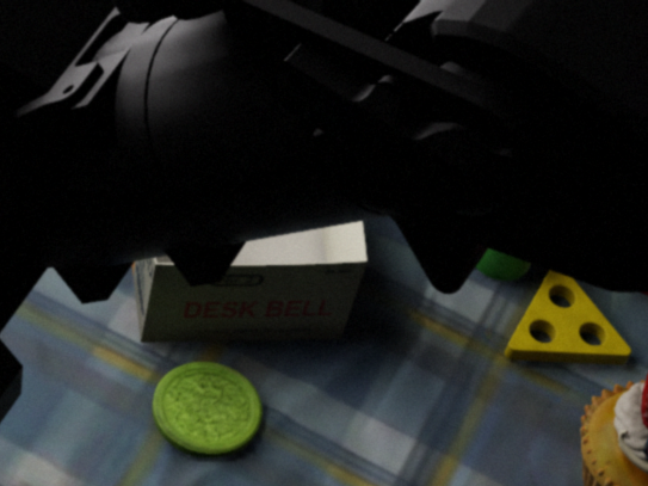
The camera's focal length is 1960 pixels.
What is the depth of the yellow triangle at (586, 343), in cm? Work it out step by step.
Real span ≈ 4.7 cm
Edges: (526, 310), (622, 364)
Span in the image = √((622 - 526)² + (364 - 310)²) = 110 px
Depth = focal length × real span / span in the image = 1960 × 4.7 / 110 = 83.7 cm
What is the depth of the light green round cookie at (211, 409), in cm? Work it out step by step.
Real span ≈ 4.5 cm
Edges: (152, 409), (262, 409)
Span in the image = 262 - 152 = 110 px
Depth = focal length × real span / span in the image = 1960 × 4.5 / 110 = 80.2 cm
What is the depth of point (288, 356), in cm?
83.1
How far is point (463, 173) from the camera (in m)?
0.375
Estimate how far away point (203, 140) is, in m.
0.442
